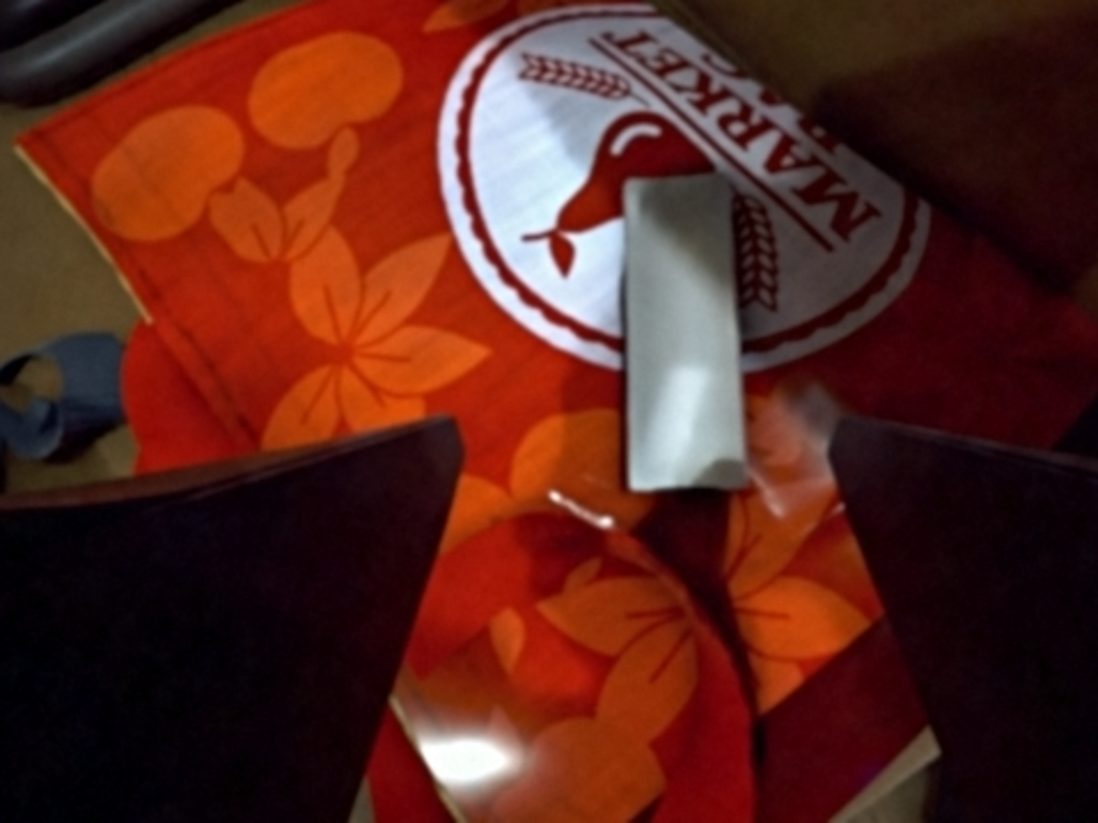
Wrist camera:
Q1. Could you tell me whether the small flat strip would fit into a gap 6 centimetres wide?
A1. yes

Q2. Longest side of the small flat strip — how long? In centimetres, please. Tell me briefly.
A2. End to end, the small flat strip spans about 9.1 centimetres.

